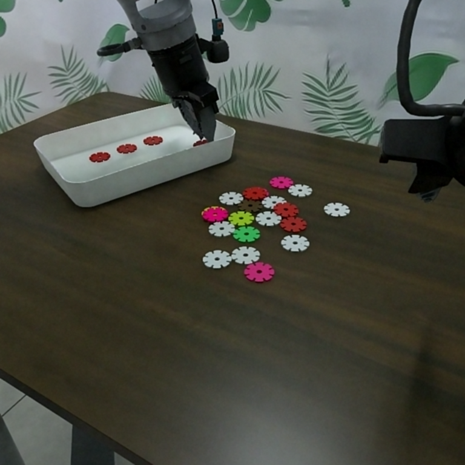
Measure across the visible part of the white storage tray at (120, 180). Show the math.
Actual span ≈ 27.5 cm
Opposite edges: (51, 175), (231, 127)
Span in pixels = sqrt((231 - 51)^2 + (175 - 127)^2) = 186 px
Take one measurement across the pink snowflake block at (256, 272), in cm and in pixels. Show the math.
Actual span ≈ 3.2 cm
Opposite edges: (244, 272), (274, 272)
Span in pixels = 274 - 244 = 30 px
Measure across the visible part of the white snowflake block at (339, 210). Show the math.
Actual span ≈ 3.2 cm
Opposite edges: (324, 210), (349, 210)
Span in pixels = 349 - 324 = 25 px
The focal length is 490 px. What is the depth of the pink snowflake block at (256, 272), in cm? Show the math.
Distance = focal length * actual span / span in pixels = 490 * 3.2 / 30 = 52.3 cm
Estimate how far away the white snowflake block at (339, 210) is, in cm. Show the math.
Distance = focal length * actual span / span in pixels = 490 * 3.2 / 25 = 62.7 cm
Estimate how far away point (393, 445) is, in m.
0.364
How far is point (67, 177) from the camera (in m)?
0.717
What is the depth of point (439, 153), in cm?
31.2
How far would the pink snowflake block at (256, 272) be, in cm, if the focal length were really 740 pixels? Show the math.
Distance = focal length * actual span / span in pixels = 740 * 3.2 / 30 = 78.9 cm
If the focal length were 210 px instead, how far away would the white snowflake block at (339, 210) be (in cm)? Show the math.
Distance = focal length * actual span / span in pixels = 210 * 3.2 / 25 = 26.9 cm
